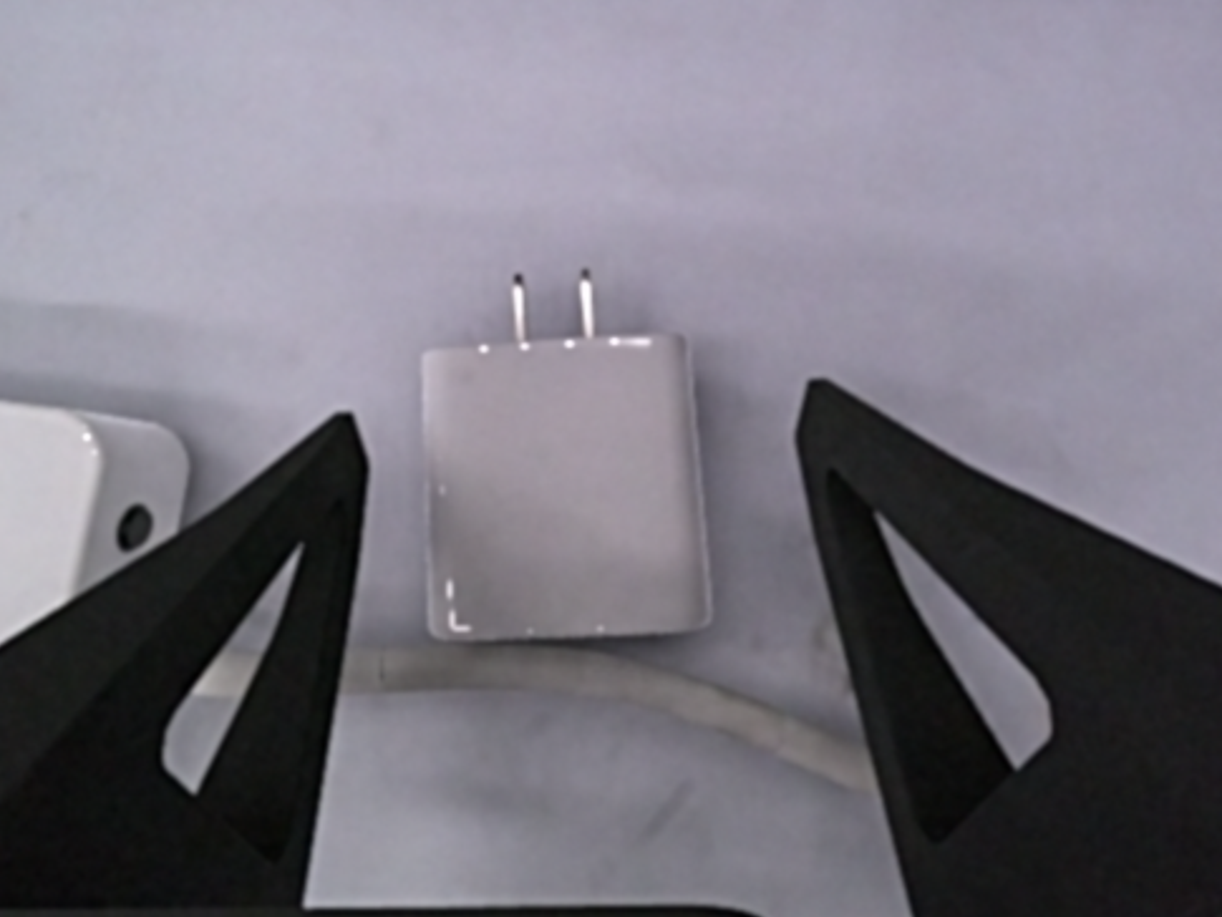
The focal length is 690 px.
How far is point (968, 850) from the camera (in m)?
0.074
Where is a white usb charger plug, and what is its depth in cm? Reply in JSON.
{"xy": [558, 550], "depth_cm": 11.1}
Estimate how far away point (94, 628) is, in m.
0.064
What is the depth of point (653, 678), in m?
0.127
